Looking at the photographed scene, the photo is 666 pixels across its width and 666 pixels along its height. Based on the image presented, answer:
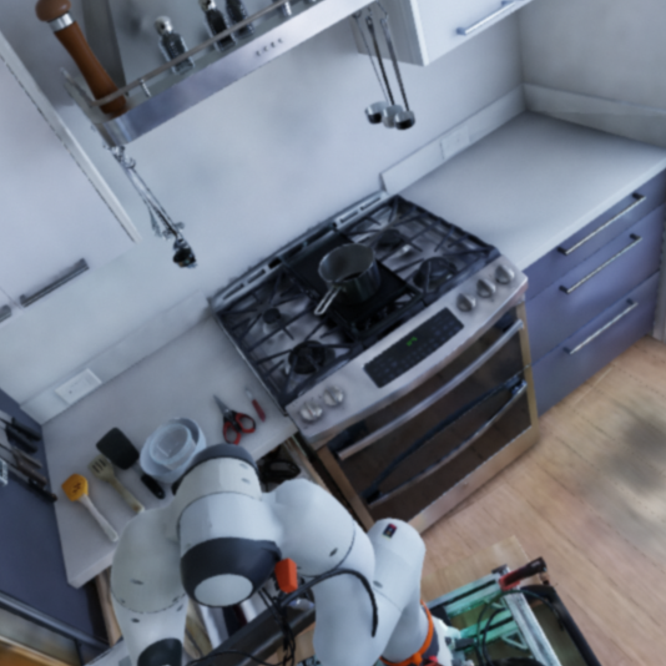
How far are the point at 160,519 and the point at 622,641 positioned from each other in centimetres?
159.9

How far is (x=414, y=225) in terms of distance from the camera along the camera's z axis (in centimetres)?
192.4

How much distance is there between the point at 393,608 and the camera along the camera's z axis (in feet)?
2.82

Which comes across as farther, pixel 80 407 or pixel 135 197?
pixel 80 407

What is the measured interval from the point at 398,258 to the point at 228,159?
62.4cm

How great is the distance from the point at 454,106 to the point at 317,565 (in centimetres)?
176.7

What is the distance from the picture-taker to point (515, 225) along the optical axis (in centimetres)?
172.2

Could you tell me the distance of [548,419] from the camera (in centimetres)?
223.6

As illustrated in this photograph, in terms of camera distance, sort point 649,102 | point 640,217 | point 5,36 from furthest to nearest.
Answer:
point 640,217 → point 649,102 → point 5,36

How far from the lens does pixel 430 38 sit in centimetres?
147.4

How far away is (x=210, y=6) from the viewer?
1068mm

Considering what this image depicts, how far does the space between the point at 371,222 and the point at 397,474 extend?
0.87 metres

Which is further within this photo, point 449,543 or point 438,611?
point 449,543

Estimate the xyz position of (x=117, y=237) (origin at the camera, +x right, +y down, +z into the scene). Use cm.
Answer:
(-51.4, -22.8, 132.3)

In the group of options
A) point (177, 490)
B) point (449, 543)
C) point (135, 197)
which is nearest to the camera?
point (177, 490)

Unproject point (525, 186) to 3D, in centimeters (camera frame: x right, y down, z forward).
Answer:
(63.7, -48.5, 183.7)

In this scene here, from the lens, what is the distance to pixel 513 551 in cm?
123.8

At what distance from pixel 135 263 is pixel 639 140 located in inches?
65.45

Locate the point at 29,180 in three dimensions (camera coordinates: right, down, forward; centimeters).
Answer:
(-64.2, -32.2, 117.0)

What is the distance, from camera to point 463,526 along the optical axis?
6.730ft

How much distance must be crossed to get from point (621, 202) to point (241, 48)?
1.28 meters

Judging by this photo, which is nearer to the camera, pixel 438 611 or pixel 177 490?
pixel 177 490

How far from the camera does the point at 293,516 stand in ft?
2.33
